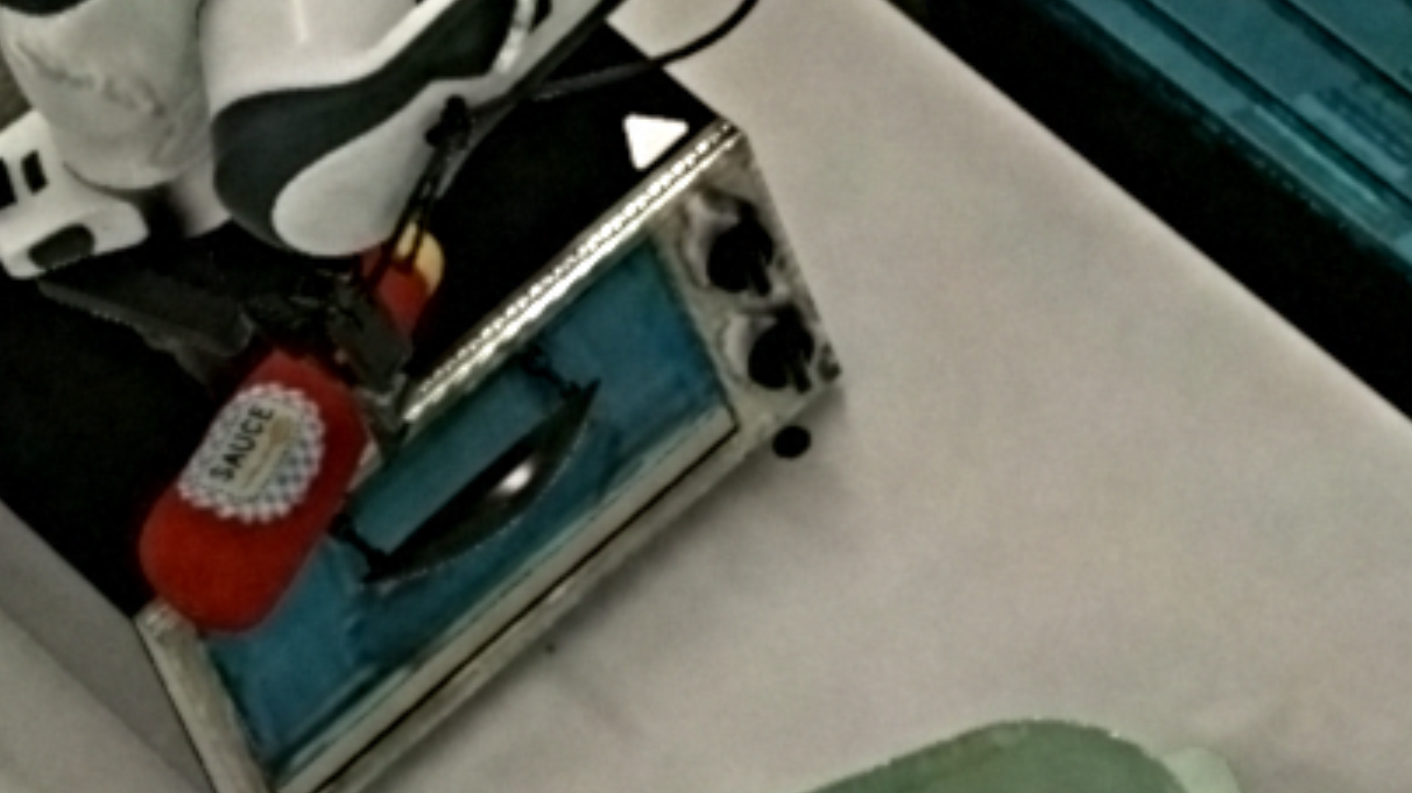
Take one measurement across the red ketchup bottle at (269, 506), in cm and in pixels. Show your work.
Real size: about 6.9 cm
Endpoints: (192, 455), (317, 538)
Size in pixels = sqrt((317 - 192)^2 + (538 - 455)^2) = 150 px
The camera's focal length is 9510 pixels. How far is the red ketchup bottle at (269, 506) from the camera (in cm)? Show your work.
Depth = focal length * real size / size in pixels = 9510 * 6.9 / 150 = 437.5 cm
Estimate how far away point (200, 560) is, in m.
4.352
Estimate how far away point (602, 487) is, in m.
4.577
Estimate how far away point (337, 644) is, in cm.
451.0
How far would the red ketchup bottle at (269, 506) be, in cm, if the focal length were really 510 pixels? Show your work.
Depth = focal length * real size / size in pixels = 510 * 6.9 / 150 = 23.5 cm
